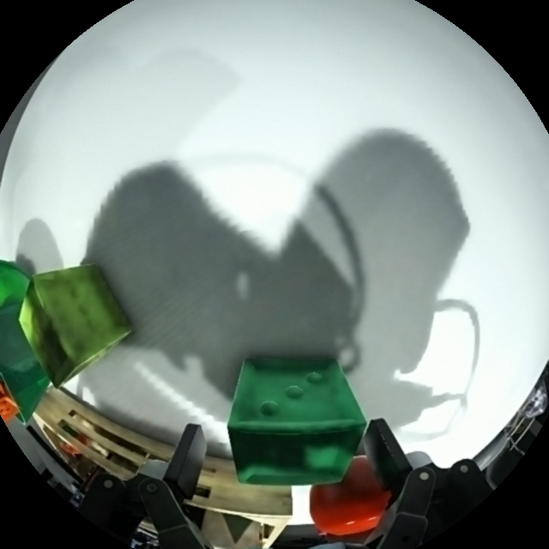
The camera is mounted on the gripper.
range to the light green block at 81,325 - 81 mm.
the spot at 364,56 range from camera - 83 mm.
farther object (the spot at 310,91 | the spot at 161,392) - The spot at 161,392.
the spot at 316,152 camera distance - 98 mm.
